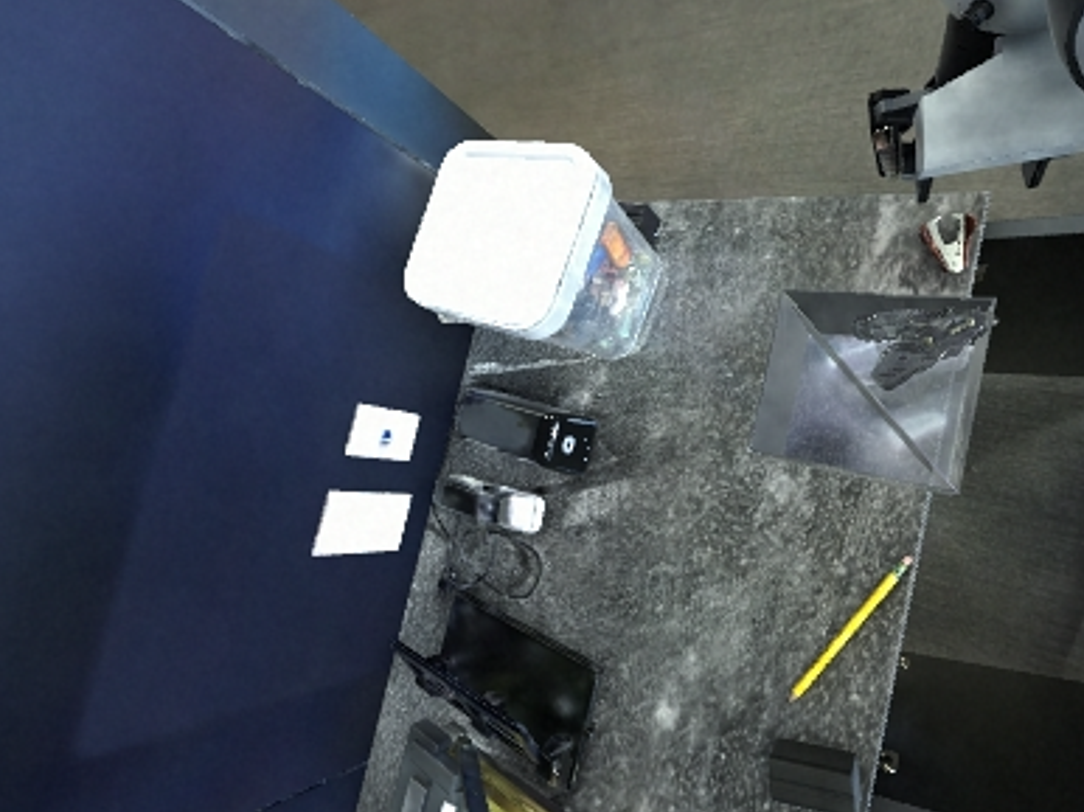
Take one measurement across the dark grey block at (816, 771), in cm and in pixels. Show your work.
Real size ≈ 6.0 cm
Edges: (809, 811), (822, 744)
Size in the image = sqrt((822 - 809)^2 + (811 - 744)^2) = 68 px
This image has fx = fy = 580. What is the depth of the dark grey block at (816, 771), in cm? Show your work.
Distance from the camera = focal length * real size / size in the image = 580 * 6.0 / 68 = 51.2 cm
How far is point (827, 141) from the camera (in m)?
1.49
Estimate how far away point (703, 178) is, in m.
1.67
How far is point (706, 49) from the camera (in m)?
1.74
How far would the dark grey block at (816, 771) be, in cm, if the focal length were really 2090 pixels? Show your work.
Distance from the camera = focal length * real size / size in the image = 2090 * 6.0 / 68 = 184.4 cm
